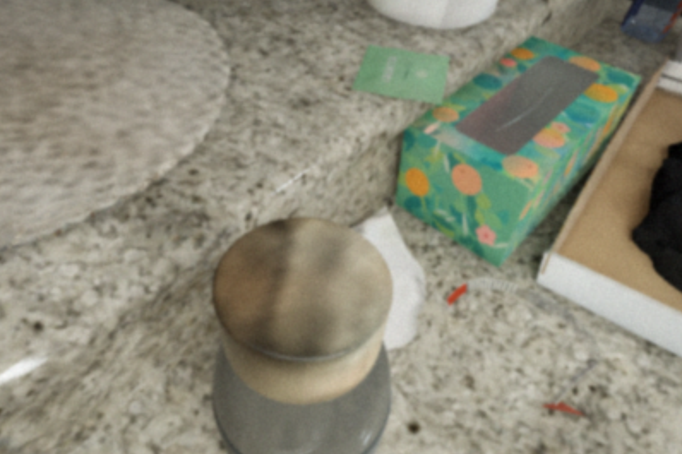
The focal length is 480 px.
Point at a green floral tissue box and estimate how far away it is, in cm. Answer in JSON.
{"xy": [520, 143], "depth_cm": 40.0}
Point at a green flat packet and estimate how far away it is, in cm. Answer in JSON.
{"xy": [424, 72], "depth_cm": 41.0}
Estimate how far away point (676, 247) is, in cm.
43.0
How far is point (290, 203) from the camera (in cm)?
33.6
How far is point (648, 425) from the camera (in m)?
0.350
